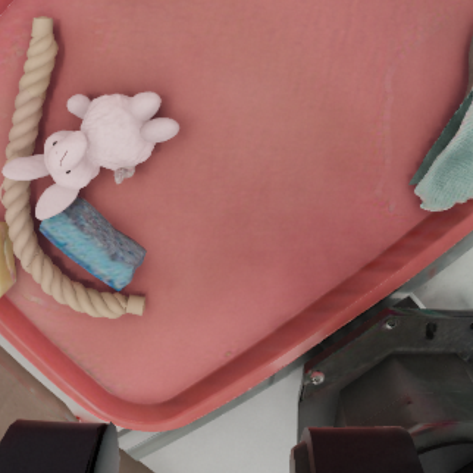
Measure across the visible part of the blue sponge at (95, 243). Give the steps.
True span ~ 5.8 cm
Endpoints: (58, 213), (133, 274)
Apparent span = sqrt((133 - 58)**2 + (274 - 213)**2) = 97 px
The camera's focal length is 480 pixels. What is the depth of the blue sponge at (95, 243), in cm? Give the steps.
Depth = focal length * true span / apparent span = 480 * 5.8 / 97 = 28.7 cm
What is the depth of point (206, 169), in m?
0.282
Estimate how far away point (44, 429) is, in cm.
10.7
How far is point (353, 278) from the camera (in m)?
0.295
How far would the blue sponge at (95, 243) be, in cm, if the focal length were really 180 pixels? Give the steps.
Depth = focal length * true span / apparent span = 180 * 5.8 / 97 = 10.8 cm
